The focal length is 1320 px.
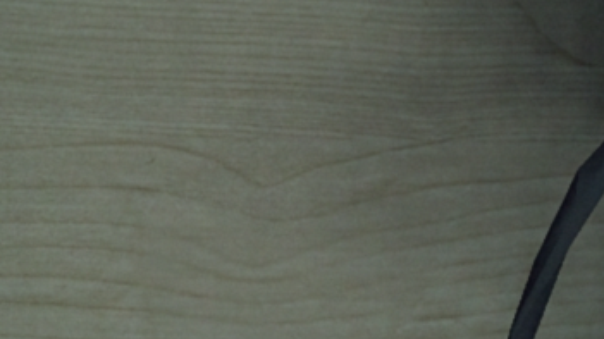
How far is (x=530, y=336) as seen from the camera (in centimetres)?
27.7

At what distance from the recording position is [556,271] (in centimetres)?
27.4

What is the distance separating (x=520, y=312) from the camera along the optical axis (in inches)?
10.81

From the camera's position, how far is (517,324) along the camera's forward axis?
27.5 cm

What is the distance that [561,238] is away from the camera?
27.0 centimetres

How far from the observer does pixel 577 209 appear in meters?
0.27

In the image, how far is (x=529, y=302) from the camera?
27.4 centimetres

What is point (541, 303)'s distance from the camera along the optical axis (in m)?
0.28
